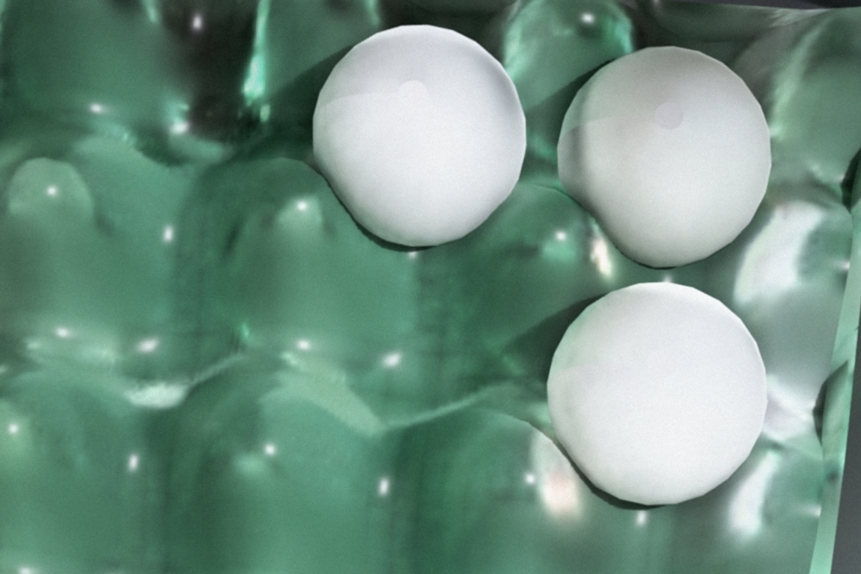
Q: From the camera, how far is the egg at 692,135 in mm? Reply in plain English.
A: That's 524 millimetres.
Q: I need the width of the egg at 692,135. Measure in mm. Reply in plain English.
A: I'd estimate 39 millimetres.
